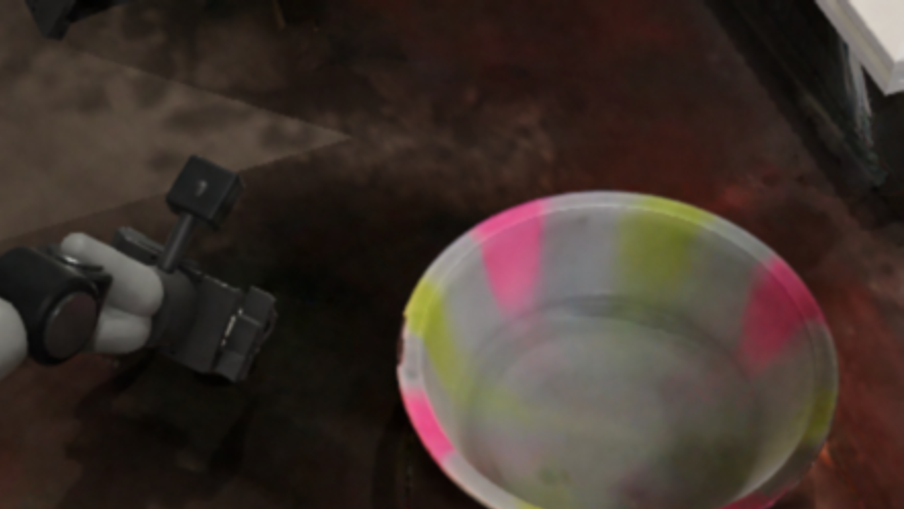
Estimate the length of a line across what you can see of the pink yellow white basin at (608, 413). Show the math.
Physical span ≈ 31.7 cm
Opposite edges: (413, 426), (823, 312)
Span in the image = √((823 − 413)² + (426 − 312)²) = 426 px
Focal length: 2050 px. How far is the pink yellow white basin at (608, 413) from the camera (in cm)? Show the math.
Distance = focal length × physical span ÷ span in the image = 2050 × 31.7 ÷ 426 = 152.5 cm
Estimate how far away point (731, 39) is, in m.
1.809
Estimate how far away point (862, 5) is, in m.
1.631
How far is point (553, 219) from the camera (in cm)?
156.1
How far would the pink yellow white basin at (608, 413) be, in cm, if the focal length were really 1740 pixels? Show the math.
Distance = focal length × physical span ÷ span in the image = 1740 × 31.7 ÷ 426 = 129.5 cm
